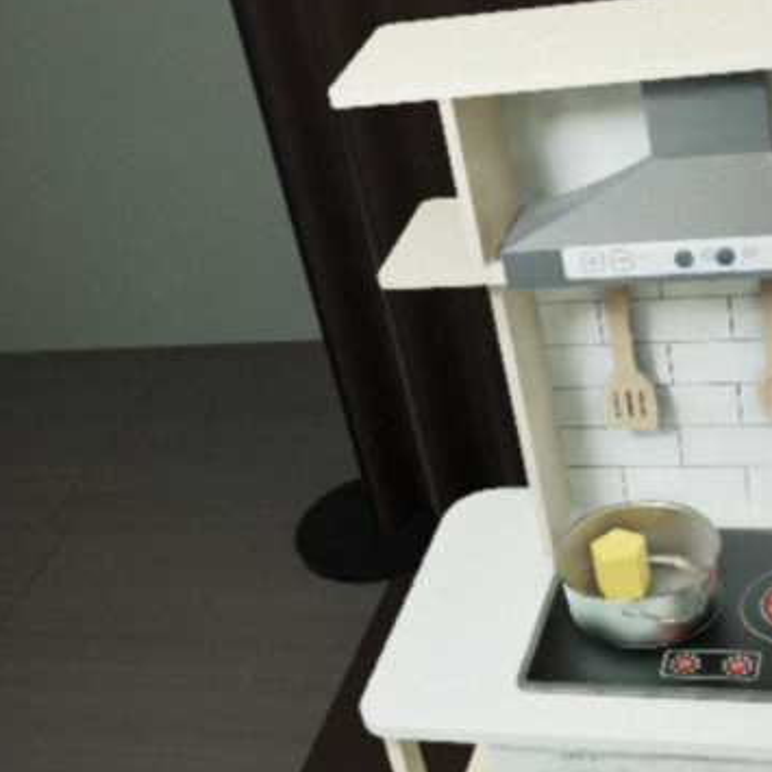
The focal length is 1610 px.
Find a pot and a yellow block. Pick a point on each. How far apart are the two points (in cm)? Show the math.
Pot: pixel (664, 605), depth ≈ 112.4 cm
Yellow block: pixel (618, 555), depth ≈ 117.8 cm
Gap across the image ≈ 4.4 cm
Depth gap = 117.8 − 112.4 = 5.4 cm
Straight-line distance = √(gap across the image² + depth gap²) = √(4.4² + 5.4²) = 7.0 cm
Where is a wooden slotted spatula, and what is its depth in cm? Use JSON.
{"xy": [616, 296], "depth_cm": 116.7}
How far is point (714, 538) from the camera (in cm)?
115.6
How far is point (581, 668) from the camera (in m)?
1.15
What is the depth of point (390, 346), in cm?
218.3
